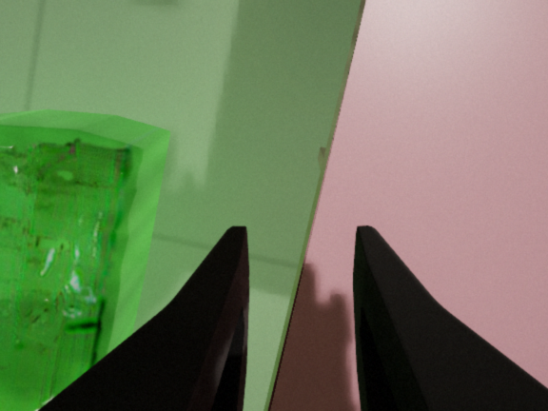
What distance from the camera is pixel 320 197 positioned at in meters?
0.232

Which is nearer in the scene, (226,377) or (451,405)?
(451,405)

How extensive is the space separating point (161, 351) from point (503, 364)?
39 millimetres

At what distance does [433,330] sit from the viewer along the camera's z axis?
0.280 ft

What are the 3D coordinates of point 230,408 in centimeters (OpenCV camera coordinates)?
(-0.7, 3.2, 11.2)

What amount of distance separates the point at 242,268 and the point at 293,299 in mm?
132

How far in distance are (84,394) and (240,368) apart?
46 millimetres

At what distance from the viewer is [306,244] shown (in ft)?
0.784

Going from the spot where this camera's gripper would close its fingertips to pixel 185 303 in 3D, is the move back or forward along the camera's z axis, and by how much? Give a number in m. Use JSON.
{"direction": "back", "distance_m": 0.036}

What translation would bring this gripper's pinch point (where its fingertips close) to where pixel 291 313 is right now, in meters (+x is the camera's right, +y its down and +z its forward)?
(0.001, 0.029, 0.111)

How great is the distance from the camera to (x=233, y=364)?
116 mm

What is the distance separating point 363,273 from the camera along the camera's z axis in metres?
0.111

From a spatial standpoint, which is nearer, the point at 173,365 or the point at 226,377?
the point at 173,365

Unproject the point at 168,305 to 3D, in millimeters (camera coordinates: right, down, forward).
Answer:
(-14, 13, 93)

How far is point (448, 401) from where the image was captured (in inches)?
2.79

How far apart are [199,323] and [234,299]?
1.7cm

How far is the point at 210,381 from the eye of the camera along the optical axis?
0.279 feet

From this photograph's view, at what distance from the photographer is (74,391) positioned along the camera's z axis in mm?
74

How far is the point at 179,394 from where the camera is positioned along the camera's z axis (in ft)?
0.239

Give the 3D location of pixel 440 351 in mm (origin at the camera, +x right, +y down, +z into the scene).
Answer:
(19, 17, 80)

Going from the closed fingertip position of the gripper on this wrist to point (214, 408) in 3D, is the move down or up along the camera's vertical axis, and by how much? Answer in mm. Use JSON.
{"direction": "down", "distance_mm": 24}

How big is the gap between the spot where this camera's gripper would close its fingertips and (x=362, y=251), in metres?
0.018

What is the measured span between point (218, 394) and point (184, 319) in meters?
0.029

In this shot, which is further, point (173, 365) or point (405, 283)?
point (405, 283)

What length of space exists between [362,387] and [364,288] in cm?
1.9
